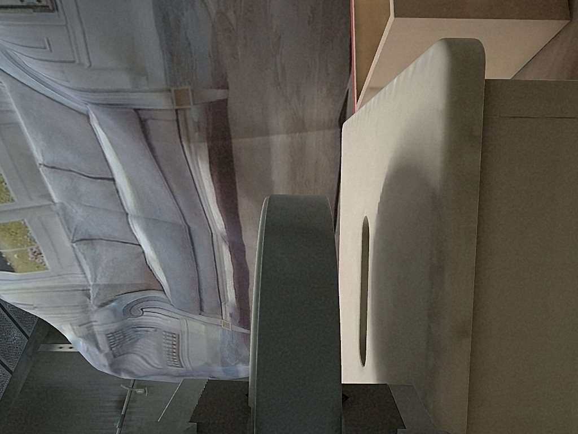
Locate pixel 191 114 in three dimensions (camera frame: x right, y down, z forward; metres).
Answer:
(-0.131, -0.138, 0.569)

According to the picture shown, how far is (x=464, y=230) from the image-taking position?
89 mm

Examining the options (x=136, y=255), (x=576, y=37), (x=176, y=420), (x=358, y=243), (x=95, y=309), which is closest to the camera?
(x=176, y=420)

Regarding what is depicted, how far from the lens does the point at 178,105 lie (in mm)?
558

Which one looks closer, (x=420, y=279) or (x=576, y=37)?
(x=420, y=279)

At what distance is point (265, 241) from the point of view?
0.282 ft

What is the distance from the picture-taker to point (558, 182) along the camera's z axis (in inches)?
3.83

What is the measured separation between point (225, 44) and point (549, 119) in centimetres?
49.2

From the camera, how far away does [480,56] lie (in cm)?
8.6

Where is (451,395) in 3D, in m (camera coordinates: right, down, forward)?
(0.036, 0.039, 0.092)

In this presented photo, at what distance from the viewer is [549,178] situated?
97 mm

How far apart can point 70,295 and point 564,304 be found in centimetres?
107.6

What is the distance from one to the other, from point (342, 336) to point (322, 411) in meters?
0.155

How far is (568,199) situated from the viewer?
98 mm

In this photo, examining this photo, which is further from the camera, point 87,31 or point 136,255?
point 136,255

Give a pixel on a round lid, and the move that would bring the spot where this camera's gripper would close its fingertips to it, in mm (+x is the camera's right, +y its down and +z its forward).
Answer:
(310, 361), offset (2, -15, -14)

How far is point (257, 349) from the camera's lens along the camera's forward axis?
0.242 feet

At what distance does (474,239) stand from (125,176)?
0.722m
